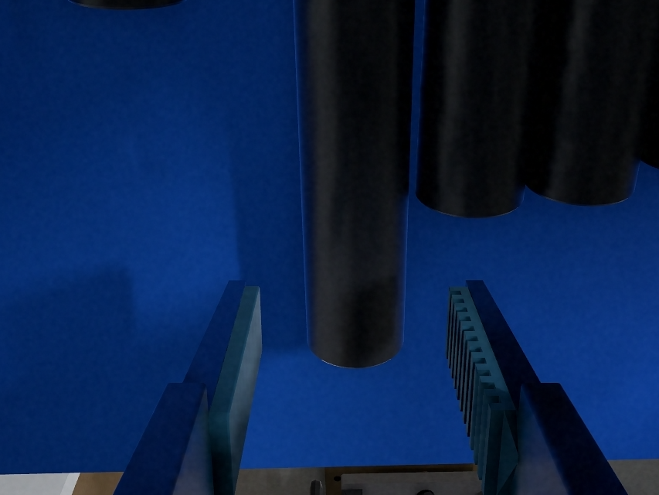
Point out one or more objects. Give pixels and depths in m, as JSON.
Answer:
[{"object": "tube", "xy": [346, 266], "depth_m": 0.171}]

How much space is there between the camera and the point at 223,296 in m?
0.15

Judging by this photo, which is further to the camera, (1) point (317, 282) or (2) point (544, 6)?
(1) point (317, 282)

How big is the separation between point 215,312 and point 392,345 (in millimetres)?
56

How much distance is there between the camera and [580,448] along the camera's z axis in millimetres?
96

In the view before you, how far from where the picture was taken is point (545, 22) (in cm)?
15.3

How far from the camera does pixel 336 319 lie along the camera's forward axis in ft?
0.59

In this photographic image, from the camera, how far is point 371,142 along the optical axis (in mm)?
157

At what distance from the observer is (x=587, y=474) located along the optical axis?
91mm

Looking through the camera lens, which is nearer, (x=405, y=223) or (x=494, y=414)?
(x=494, y=414)

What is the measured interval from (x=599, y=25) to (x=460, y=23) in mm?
27

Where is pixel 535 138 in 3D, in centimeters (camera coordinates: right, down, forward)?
(4.5, -2.4, 16.5)

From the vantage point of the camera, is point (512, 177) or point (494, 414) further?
point (512, 177)

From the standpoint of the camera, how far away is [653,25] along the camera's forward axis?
146mm

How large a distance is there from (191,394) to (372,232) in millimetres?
70

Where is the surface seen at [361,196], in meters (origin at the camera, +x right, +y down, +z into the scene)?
(0.007, -0.011, 0.162)

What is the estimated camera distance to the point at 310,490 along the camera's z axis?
0.61 meters

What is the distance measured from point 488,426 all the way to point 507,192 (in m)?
0.06
